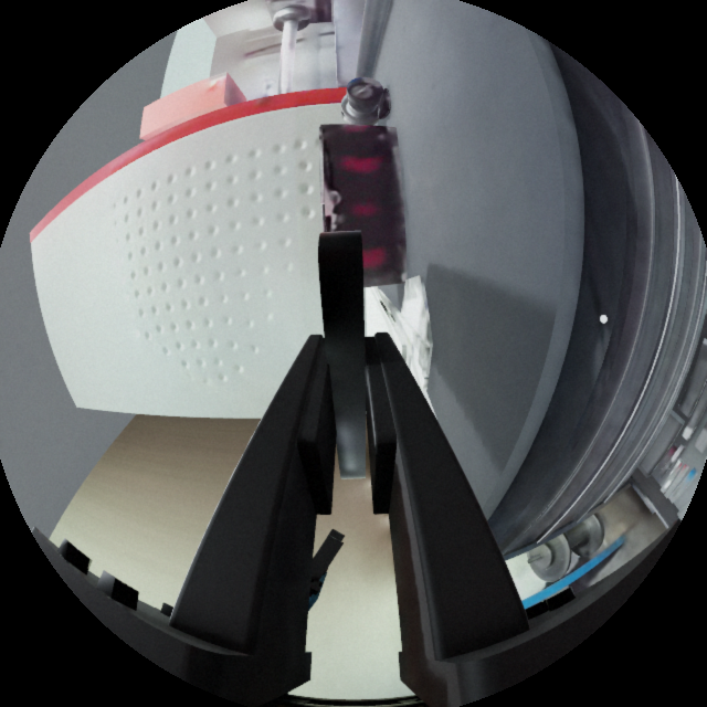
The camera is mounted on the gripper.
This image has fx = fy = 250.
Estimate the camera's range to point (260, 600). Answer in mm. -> Approx. 14 mm
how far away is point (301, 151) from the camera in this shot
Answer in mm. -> Approx. 388 mm
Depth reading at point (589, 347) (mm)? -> Approx. 77 mm
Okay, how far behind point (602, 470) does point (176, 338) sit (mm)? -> Approx. 402 mm
